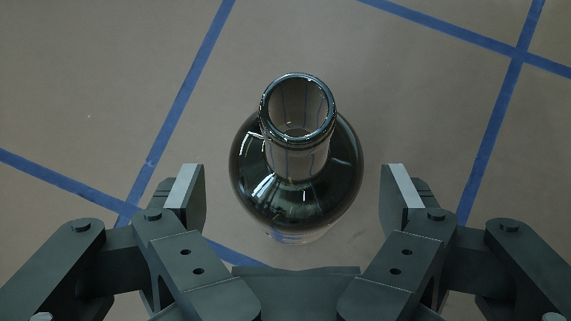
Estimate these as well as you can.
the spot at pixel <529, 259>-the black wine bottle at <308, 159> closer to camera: The spot at pixel <529, 259>.
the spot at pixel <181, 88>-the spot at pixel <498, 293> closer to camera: The spot at pixel <498, 293>.
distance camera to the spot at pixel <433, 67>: 472 millimetres.
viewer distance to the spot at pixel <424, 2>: 484 millimetres.
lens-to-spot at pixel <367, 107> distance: 466 millimetres.
